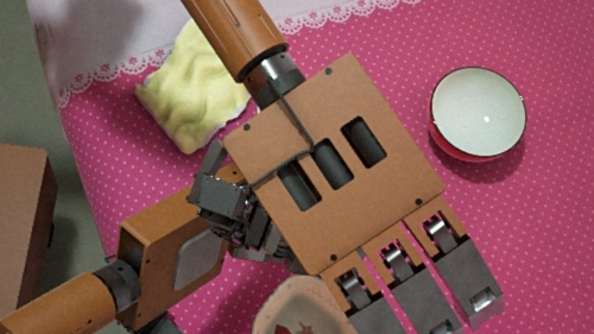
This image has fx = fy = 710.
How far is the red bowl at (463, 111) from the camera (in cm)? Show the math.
Real size ≈ 13.7 cm
Edge pixels: (426, 114), (525, 114)
Apparent size = 525 − 426 = 99 px
Distance from the camera = focal length × real size / apparent size = 710 × 13.7 / 99 = 98.3 cm
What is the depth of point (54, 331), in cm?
56.5
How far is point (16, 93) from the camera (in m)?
1.526
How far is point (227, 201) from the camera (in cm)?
51.9
